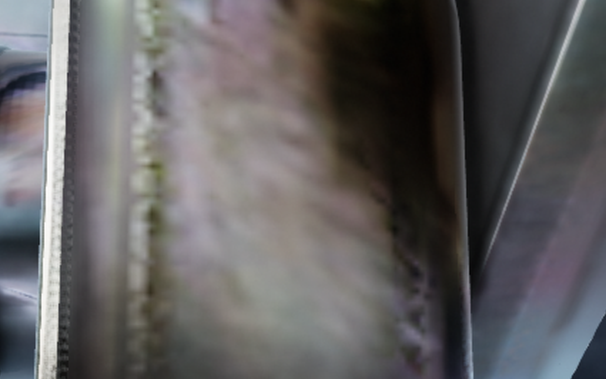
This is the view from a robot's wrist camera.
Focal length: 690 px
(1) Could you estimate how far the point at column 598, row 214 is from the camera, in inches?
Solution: roughly 6.3 inches
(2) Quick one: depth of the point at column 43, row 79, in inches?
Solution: roughly 26.8 inches
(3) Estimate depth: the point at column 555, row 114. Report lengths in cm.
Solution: roughly 14.1 centimeters
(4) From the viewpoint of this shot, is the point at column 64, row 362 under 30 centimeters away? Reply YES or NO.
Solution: YES
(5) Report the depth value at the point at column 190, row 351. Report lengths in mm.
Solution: roughly 136 millimeters
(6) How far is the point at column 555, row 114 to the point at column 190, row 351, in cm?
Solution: roughly 8.7 centimeters
